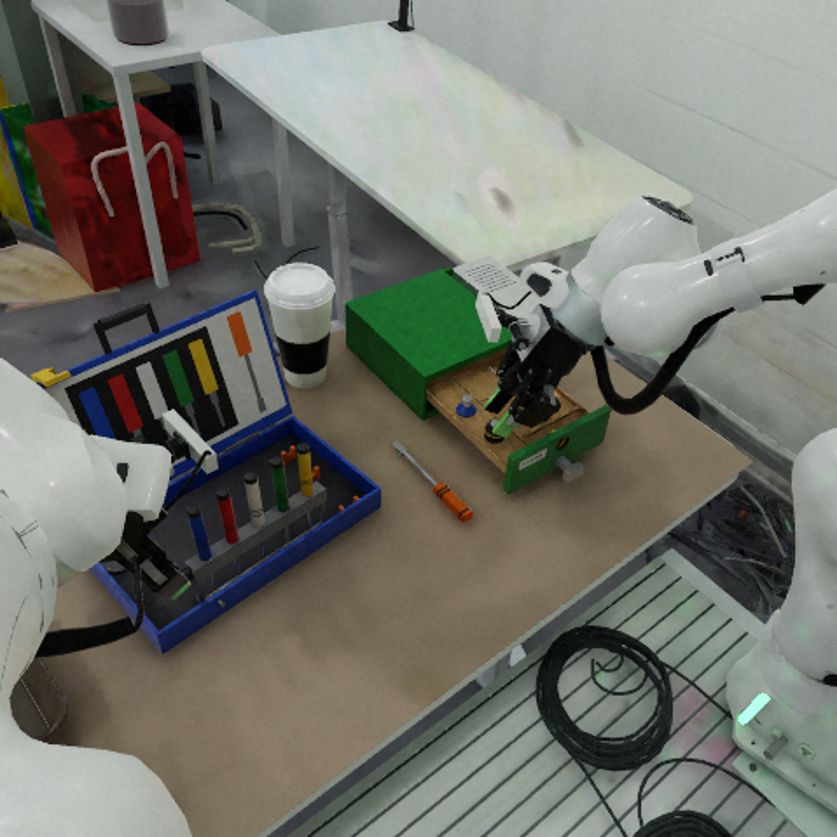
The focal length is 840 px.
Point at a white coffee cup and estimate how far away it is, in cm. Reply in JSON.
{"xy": [294, 341], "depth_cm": 117.0}
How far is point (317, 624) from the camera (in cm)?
95.1
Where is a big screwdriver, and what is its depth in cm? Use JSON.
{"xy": [462, 512], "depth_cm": 107.2}
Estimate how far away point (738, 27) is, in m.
2.083
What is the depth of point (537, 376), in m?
1.050
